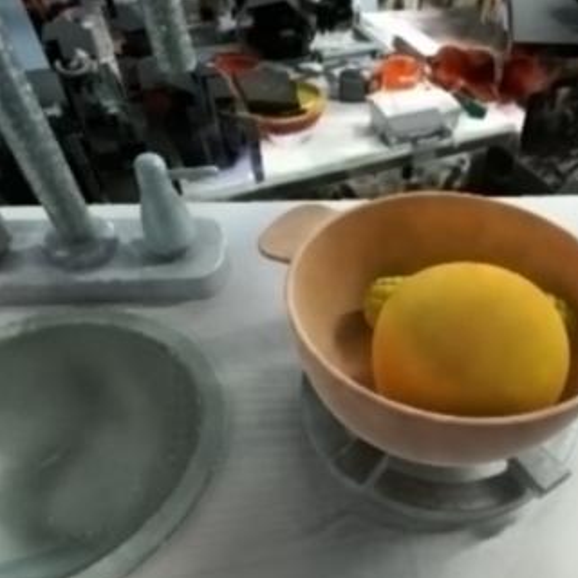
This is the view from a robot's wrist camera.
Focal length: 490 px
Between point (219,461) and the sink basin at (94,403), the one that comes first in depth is point (219,461).
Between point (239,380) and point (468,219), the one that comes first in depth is point (468,219).
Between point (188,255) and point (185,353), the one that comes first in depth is point (185,353).
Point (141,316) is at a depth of 28.8 centimetres.
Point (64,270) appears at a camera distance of 30.3 centimetres.
